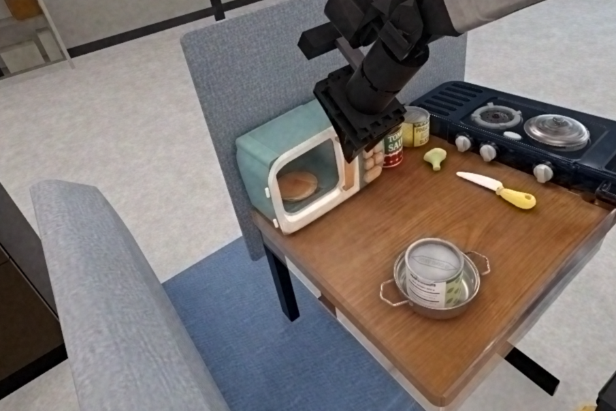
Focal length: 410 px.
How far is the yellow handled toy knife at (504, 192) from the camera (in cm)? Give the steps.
True span ≈ 13.2 cm
Endpoints: (456, 172), (534, 205)
Span in the image = √((534 - 456)² + (205 - 172)²) = 85 px
Distance = focal length · true span / span in the image = 410 · 13.2 / 85 = 63.7 cm
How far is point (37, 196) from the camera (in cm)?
60.5
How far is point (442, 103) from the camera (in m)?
0.82
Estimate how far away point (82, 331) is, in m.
0.40
